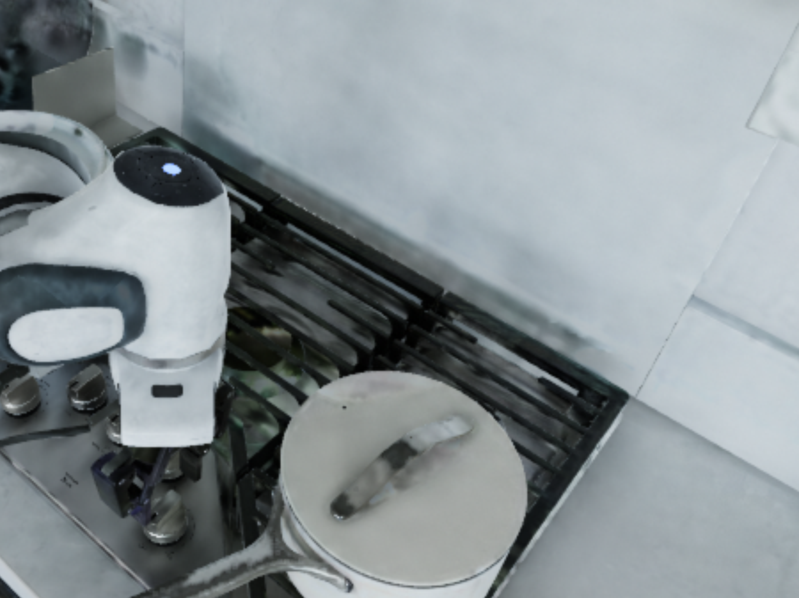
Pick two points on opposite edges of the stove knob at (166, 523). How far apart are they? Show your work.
Real size ≈ 4.4 cm
Endpoints: (155, 498), (175, 540)
Apparent size = sqrt((175 - 155)^2 + (540 - 498)^2) = 47 px
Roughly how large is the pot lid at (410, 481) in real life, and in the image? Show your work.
Real size ≈ 20.0 cm
Endpoints: (289, 421), (516, 534)
Apparent size = sqrt((516 - 289)^2 + (534 - 421)^2) = 254 px
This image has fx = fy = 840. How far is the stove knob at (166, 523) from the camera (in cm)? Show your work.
Distance from the camera = focal length * real size / apparent size = 840 * 4.4 / 47 = 78.6 cm
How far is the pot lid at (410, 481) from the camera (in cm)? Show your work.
Distance from the camera = focal length * real size / apparent size = 840 * 20.0 / 254 = 66.1 cm
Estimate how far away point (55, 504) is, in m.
0.819
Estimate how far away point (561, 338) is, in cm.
103.2
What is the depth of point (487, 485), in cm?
67.9
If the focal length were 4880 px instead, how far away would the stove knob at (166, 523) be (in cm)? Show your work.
Distance from the camera = focal length * real size / apparent size = 4880 * 4.4 / 47 = 456.9 cm
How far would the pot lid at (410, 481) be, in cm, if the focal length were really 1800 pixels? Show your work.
Distance from the camera = focal length * real size / apparent size = 1800 * 20.0 / 254 = 141.7 cm
